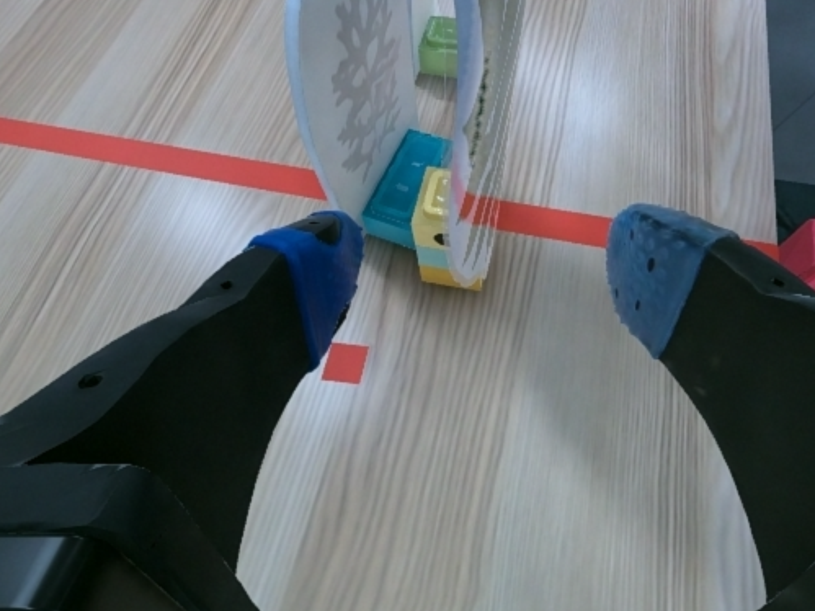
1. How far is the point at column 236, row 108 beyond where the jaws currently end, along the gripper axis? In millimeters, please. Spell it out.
Two hundred twenty-seven millimetres
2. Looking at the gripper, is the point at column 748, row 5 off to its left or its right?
Right
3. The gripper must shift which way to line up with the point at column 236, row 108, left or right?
Left
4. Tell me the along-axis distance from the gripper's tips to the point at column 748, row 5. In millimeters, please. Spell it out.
Two hundred ninety millimetres
